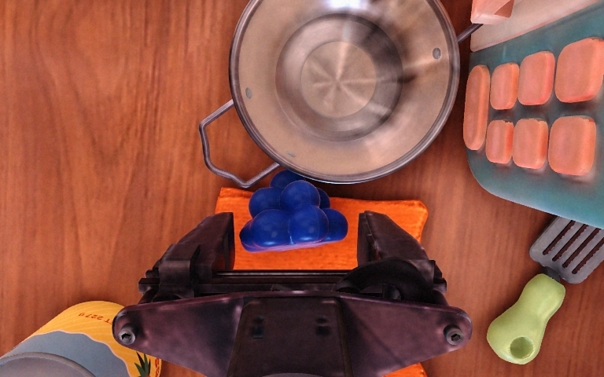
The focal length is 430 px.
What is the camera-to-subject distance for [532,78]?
0.14 metres

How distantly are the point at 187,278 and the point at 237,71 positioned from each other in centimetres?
9.2

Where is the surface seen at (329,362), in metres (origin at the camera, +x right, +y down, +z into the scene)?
(0.006, 0.038, 0.094)

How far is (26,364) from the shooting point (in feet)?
0.59

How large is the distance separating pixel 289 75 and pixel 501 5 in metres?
0.10

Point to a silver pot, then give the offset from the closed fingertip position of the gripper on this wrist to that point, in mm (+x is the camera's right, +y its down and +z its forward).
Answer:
[333,78], offset (18, -74, 26)

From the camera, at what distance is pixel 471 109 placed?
0.20 meters

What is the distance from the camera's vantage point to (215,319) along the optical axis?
0.12m

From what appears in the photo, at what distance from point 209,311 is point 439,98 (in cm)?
13.3

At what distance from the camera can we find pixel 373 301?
12.0cm

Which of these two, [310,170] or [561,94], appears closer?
[561,94]

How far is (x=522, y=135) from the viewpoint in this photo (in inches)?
5.93

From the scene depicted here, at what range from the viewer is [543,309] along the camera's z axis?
0.21 m

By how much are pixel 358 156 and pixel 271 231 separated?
0.06m

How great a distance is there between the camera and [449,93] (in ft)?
0.60

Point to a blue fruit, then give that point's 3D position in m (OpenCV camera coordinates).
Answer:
(296, 216), at (-0.002, 0.011, 0.173)

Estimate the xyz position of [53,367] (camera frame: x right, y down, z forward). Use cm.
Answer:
(-10.3, 7.4, 18.0)

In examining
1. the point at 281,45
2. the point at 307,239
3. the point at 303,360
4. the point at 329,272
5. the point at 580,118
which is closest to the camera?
the point at 303,360

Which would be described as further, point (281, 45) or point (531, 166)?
point (281, 45)
